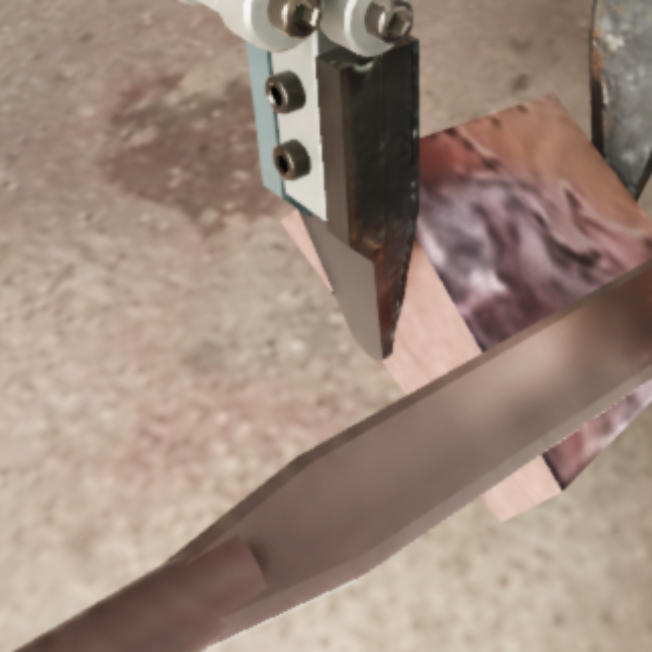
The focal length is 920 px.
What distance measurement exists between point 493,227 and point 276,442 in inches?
6.99

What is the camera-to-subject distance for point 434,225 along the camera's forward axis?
0.444 feet

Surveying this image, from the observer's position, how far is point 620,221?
16.3cm

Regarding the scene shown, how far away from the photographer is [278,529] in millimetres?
84

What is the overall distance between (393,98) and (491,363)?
3.6cm

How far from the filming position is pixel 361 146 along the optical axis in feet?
0.370

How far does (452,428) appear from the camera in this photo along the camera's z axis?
9.3 cm

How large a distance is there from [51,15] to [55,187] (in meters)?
0.109

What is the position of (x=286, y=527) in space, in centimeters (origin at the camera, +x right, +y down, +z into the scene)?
(-0.3, 1.8, 8.4)

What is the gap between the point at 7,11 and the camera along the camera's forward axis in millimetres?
440

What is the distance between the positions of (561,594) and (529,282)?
0.514 ft

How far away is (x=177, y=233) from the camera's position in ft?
1.171

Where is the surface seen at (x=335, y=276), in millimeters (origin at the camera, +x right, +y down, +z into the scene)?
(2, -8, 144)

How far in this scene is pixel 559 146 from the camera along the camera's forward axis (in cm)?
16.7

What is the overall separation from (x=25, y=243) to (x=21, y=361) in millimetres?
53

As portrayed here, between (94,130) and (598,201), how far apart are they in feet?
0.911

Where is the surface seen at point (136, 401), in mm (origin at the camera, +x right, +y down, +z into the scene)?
(-63, 25, 320)

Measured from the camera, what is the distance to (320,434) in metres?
0.305
